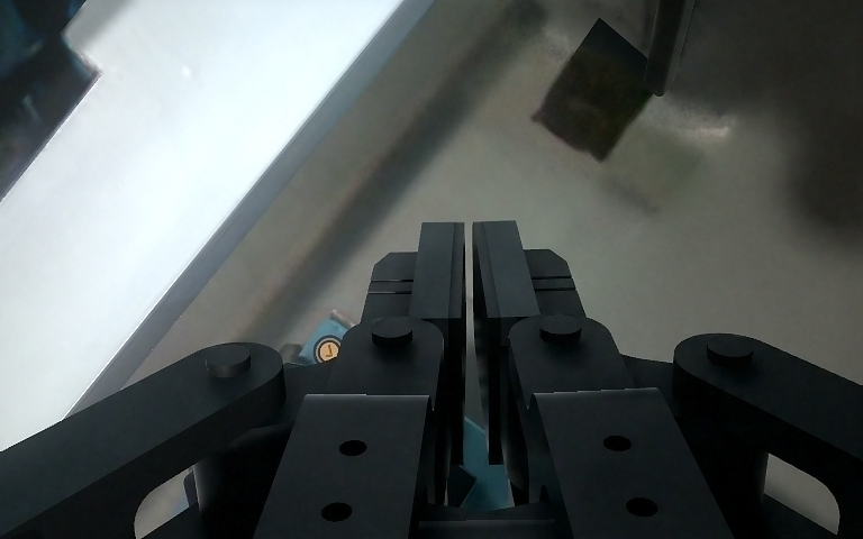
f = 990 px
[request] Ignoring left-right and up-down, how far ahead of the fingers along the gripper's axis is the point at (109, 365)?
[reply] Approximately 18.6cm.
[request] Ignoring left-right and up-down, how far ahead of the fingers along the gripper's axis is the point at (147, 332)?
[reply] Approximately 19.9cm.
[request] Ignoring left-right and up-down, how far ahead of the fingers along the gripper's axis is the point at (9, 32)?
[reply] Approximately 26.1cm.
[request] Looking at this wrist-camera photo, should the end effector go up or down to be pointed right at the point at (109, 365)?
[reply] It has to go down to point at the point at (109, 365).
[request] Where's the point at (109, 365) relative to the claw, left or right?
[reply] Pretty sure it's left.
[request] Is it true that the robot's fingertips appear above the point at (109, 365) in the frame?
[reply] Yes.
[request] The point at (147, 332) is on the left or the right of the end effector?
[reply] Going by the photo, left.
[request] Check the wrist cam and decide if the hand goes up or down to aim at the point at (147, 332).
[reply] That's a move down.
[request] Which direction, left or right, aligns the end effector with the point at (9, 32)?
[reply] For the point at (9, 32), it's left.
